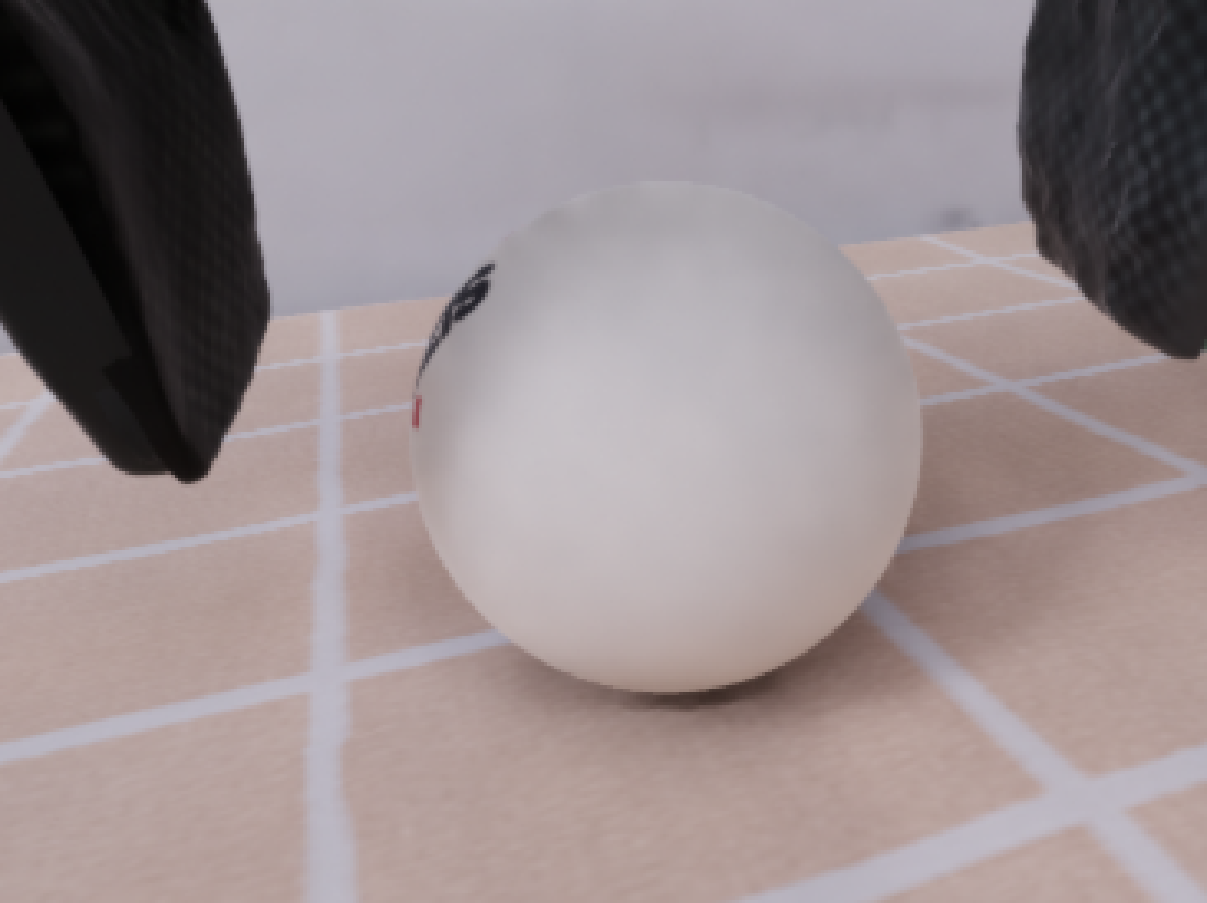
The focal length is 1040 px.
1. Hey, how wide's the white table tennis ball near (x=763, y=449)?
around 0.036m
